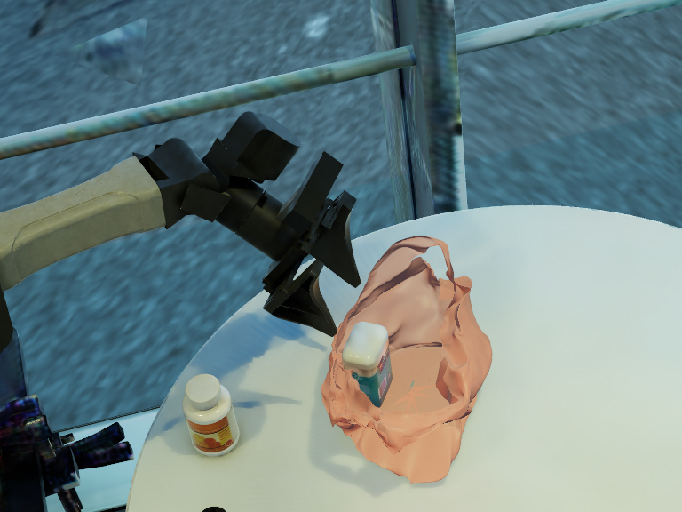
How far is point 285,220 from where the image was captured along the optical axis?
1.46 metres

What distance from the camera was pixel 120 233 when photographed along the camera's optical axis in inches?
56.85

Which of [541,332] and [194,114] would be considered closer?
[541,332]

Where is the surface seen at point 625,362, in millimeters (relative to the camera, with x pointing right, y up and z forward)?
(338, -126, 1693)

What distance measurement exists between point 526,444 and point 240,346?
379 mm

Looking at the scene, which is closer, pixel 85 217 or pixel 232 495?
pixel 85 217

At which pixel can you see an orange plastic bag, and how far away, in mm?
(420, 421), 1539 mm

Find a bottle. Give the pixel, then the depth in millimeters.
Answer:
(210,427), 1615 millimeters

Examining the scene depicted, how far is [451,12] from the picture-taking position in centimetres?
223.7

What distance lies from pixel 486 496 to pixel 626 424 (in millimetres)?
187

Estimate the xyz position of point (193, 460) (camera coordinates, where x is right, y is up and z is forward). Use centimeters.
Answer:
(-17.1, -23.7, 165.8)

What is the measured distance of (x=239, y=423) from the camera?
5.538 feet

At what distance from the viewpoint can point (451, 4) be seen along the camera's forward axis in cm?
222.4

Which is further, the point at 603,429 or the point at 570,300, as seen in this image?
the point at 570,300

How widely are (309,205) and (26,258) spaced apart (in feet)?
0.94

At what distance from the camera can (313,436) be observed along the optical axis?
1665mm

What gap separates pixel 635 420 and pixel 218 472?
18.95 inches

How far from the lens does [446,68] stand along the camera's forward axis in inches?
91.10

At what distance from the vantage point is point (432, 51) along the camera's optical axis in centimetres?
228.3
